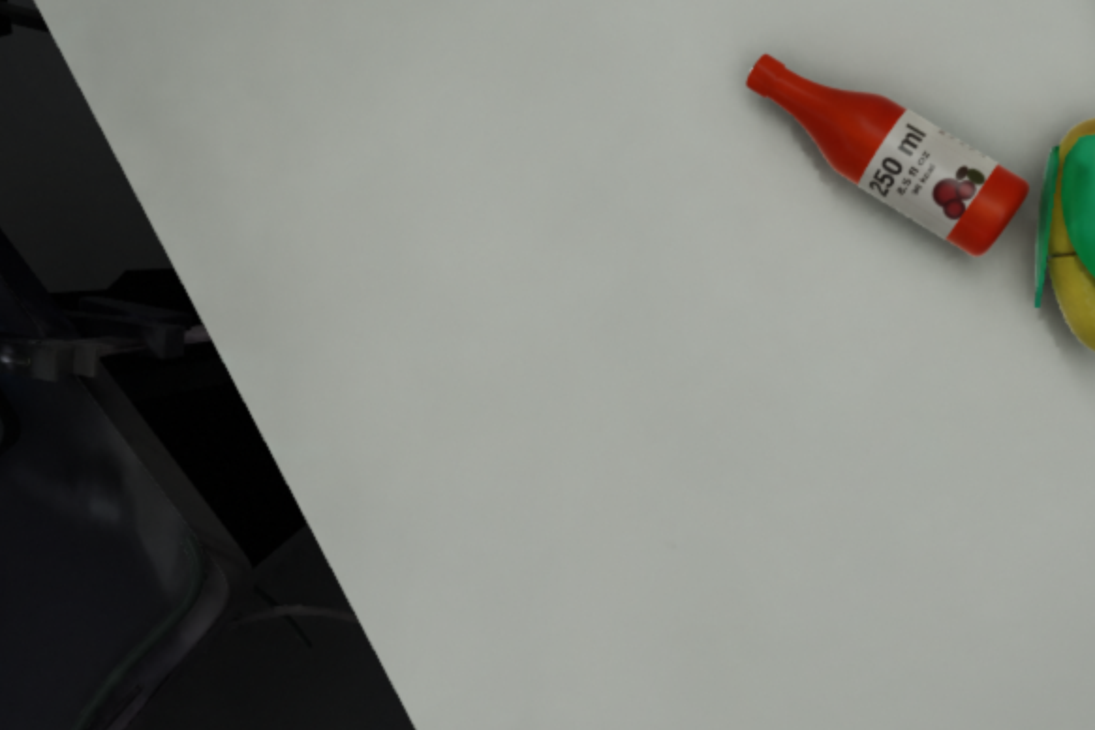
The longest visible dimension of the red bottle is 11.0 cm.
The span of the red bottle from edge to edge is 3.2 cm.
